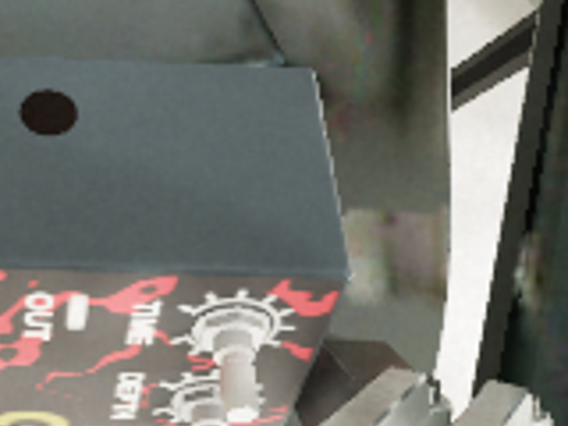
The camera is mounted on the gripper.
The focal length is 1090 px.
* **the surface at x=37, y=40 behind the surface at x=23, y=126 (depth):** 163 millimeters.
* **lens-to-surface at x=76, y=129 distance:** 187 millimeters.
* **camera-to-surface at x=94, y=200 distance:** 180 millimeters.
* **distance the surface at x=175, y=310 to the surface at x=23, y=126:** 41 millimeters.
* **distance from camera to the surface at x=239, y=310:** 186 millimeters.
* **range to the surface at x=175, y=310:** 185 millimeters.
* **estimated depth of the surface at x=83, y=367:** 196 millimeters.
